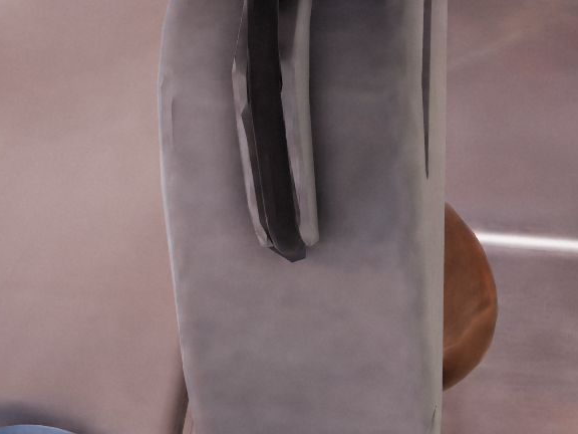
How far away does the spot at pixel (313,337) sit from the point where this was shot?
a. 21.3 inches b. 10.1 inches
b
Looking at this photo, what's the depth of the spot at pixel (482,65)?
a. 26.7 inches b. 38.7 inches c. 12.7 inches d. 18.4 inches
a
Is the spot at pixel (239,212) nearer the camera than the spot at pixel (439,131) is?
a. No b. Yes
b
